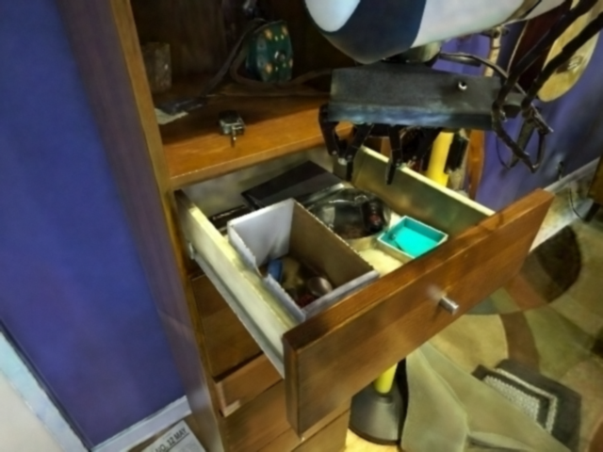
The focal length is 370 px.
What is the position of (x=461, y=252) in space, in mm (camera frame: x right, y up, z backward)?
(143, -24, -336)

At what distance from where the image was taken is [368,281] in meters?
0.345

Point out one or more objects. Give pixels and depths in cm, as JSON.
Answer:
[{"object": "dark flat case", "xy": [310, 179], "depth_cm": 55.7}]

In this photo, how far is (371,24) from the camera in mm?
190

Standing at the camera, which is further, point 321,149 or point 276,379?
point 276,379

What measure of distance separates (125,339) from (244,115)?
0.745 m

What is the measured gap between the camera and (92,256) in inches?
32.72

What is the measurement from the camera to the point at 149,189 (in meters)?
0.461

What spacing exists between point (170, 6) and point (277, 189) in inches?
16.15

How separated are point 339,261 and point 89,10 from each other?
371mm

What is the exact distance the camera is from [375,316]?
0.974 ft

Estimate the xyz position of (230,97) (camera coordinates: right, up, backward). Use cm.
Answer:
(-12.2, 22.0, -64.1)

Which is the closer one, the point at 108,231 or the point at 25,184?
the point at 25,184

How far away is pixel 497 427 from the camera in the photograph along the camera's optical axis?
1.221m

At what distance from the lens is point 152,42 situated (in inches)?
26.03

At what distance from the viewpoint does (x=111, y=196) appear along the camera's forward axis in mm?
789

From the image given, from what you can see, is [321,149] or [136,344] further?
[136,344]

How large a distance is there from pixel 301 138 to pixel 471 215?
0.239 meters
